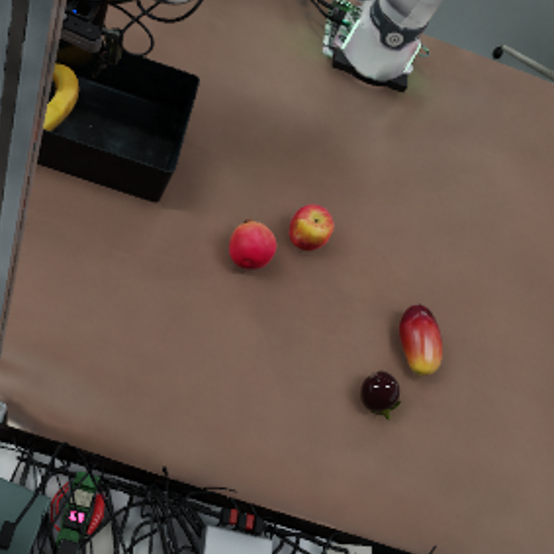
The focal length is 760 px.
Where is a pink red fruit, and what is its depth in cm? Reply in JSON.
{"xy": [259, 249], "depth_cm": 123.0}
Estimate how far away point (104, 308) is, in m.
1.166
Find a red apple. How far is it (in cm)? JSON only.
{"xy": [308, 218], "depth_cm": 129.6}
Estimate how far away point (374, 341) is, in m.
1.273
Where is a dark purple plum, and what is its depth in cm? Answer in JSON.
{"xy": [384, 400], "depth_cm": 116.0}
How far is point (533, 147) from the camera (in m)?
1.693
